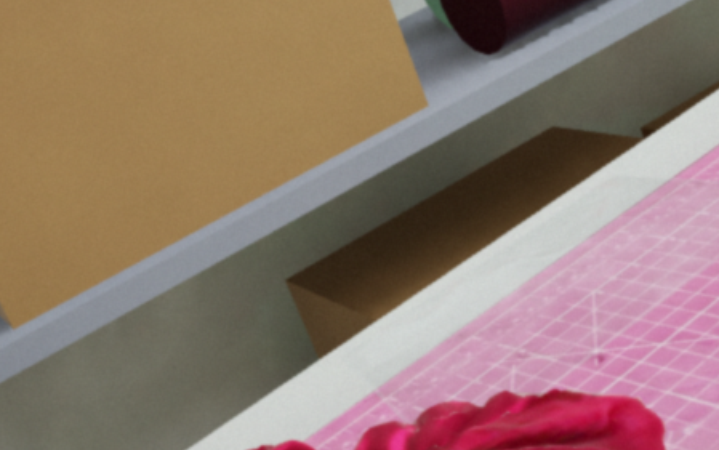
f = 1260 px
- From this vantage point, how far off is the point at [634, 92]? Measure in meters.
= 1.599
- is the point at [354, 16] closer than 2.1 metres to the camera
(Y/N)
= Y
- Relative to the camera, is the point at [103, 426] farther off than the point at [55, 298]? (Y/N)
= Y
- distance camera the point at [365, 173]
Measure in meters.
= 1.006
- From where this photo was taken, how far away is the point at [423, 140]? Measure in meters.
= 1.026
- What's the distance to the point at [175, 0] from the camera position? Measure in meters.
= 0.937
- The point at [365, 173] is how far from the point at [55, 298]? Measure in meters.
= 0.259
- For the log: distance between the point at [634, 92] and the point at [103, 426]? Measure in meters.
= 0.776
